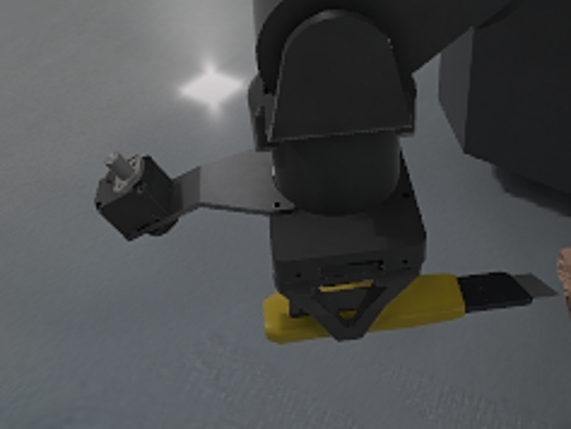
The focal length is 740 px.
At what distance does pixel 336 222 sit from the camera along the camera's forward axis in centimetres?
31.8

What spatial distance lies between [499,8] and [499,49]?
324mm

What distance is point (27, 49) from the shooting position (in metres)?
0.94

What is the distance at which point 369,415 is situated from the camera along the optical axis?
1.727 ft

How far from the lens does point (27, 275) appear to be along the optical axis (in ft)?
2.16

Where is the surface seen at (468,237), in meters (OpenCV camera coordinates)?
(0.161, 0.020, 0.639)

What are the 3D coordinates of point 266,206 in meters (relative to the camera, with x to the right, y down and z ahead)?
(-0.008, -0.004, 0.325)

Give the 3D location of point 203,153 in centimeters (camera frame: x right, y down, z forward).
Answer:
(-8.0, -6.2, 75.8)

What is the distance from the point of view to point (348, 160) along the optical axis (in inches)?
11.81

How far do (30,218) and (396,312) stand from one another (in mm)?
432

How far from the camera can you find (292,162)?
1.015ft

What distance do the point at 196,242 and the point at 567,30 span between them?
1.170ft

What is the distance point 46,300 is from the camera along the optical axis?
2.087 feet

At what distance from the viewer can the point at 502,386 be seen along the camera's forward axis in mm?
530

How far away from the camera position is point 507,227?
643 millimetres
